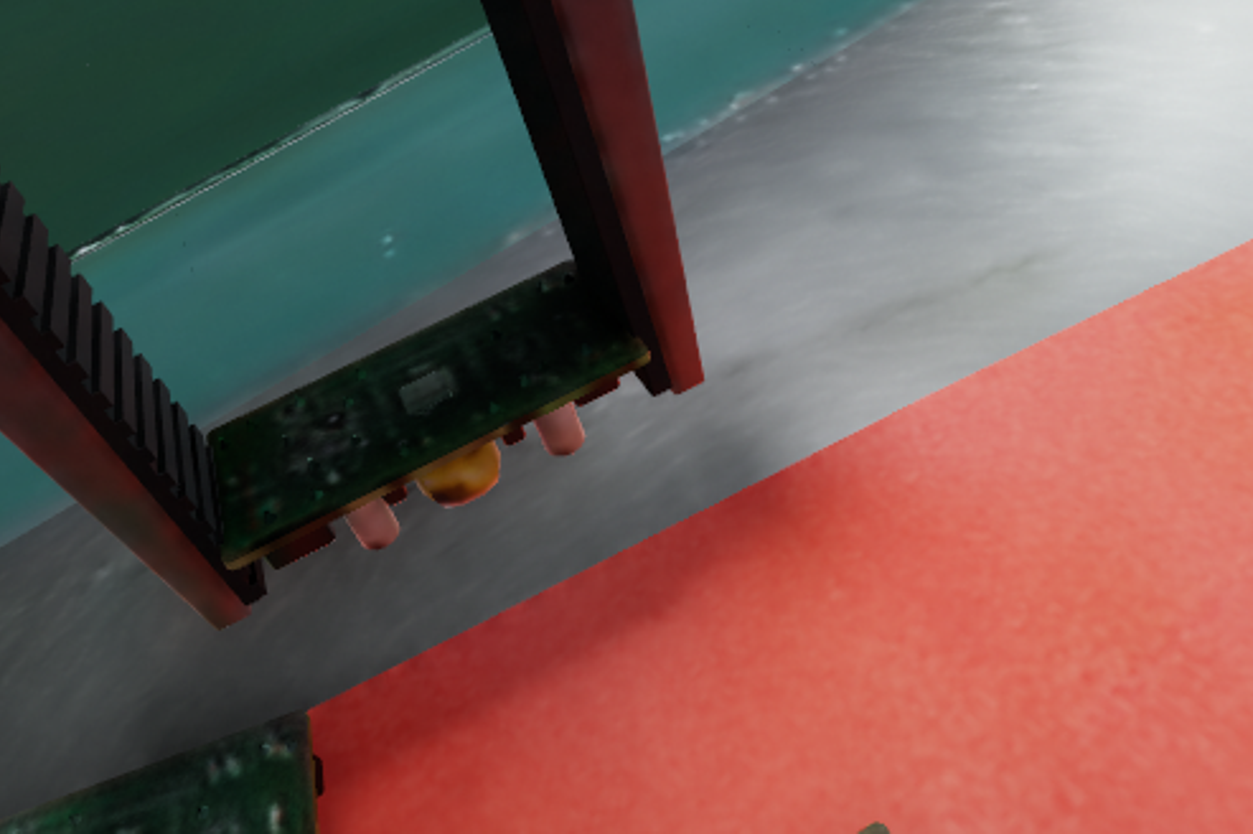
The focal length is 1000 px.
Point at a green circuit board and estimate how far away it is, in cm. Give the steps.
Location: (280, 479)
Endpoints: (223, 523), (627, 330)
Span in the image = sqrt((627 - 223)^2 + (523 - 330)^2) = 448 px
True span: about 5.6 cm
Distance from the camera = focal length * true span / span in the image = 1000 * 5.6 / 448 = 12.5 cm
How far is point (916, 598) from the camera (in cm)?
15.2
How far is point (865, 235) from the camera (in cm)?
20.7
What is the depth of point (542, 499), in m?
0.182
